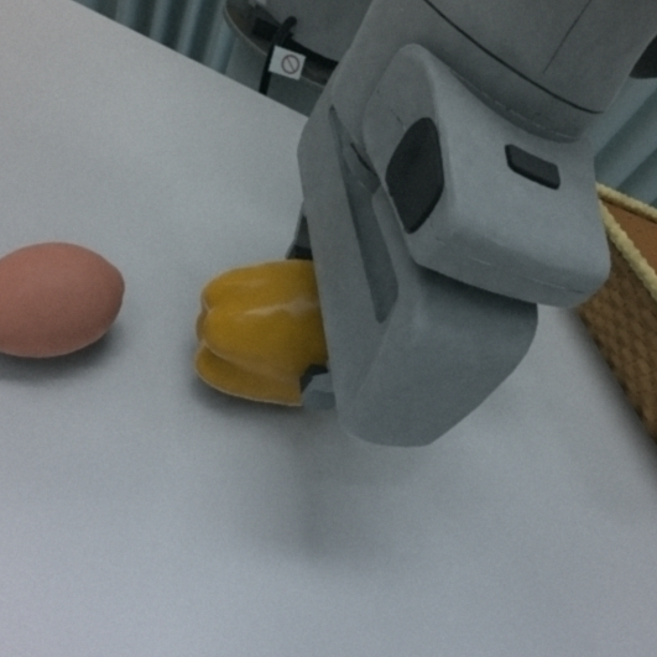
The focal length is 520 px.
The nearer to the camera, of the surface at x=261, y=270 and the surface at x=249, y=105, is the surface at x=261, y=270.
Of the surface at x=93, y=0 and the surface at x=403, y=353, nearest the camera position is the surface at x=403, y=353.
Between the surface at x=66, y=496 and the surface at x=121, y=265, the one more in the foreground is the surface at x=66, y=496.
